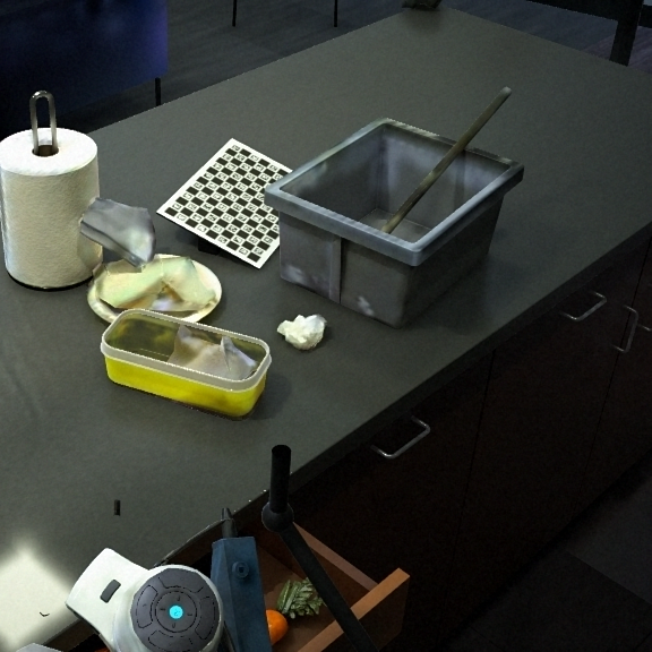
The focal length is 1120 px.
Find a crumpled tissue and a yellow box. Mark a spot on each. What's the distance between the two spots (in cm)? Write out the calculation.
Crumpled tissue: pixel (307, 332), depth ≈ 166.4 cm
Yellow box: pixel (142, 376), depth ≈ 156.3 cm
Difference in the image plane ≈ 24.7 cm
Depth difference = 166.4 - 156.3 = 10.1 cm
Distance = √(difference in the image plane² + depth difference²) = √(24.7² + 10.1²) = 26.7 cm
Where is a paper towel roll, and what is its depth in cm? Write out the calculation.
Pixel: (65, 205)
Opposite edges: (65, 129), (84, 280)
Span in the image = √((84 - 65)² + (280 - 129)²) = 152 px
Physical span ≈ 24.1 cm
Distance from the camera = focal length · physical span / span in the image = 1120 · 24.1 / 152 = 177.6 cm
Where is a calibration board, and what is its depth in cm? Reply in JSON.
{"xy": [223, 222], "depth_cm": 189.8}
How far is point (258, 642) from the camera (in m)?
1.016
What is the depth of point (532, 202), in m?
2.032
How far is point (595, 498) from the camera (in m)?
2.704
